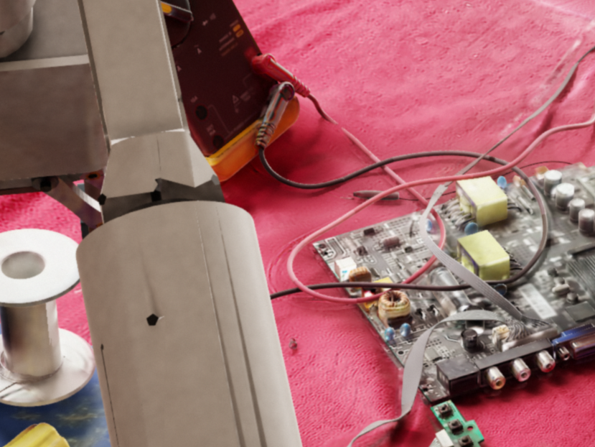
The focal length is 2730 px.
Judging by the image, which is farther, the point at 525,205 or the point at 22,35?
the point at 525,205

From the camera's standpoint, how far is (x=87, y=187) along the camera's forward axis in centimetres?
107.8

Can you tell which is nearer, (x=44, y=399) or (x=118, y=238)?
(x=118, y=238)

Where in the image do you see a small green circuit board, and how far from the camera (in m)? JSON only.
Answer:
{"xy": [457, 430], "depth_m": 1.331}

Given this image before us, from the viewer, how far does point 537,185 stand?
4.906 ft

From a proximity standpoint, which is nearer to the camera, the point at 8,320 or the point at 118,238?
the point at 118,238

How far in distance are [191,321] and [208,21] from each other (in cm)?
76.3

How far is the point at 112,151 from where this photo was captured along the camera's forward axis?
78.5 cm

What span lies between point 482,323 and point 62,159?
0.423 meters

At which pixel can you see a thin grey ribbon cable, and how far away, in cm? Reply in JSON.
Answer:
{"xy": [504, 305], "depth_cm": 138.7}

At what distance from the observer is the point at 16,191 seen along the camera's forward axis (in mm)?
1053

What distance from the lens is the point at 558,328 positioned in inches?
54.87

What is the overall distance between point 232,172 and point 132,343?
2.420ft

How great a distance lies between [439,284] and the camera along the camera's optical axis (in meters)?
1.409

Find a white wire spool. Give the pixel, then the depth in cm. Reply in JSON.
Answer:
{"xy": [43, 269], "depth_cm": 113.7}

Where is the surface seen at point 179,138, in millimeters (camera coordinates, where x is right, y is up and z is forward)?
(-34, 25, 786)

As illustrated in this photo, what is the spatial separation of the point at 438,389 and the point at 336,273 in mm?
110

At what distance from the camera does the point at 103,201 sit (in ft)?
2.566

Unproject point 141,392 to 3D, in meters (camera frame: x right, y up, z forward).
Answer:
(-0.043, -0.047, 0.755)

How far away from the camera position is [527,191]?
148.7cm
